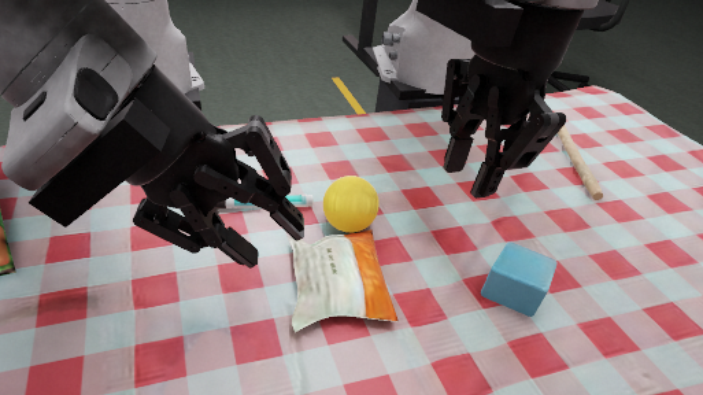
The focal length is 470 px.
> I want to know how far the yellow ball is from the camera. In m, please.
0.489 m
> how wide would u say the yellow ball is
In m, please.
0.060 m
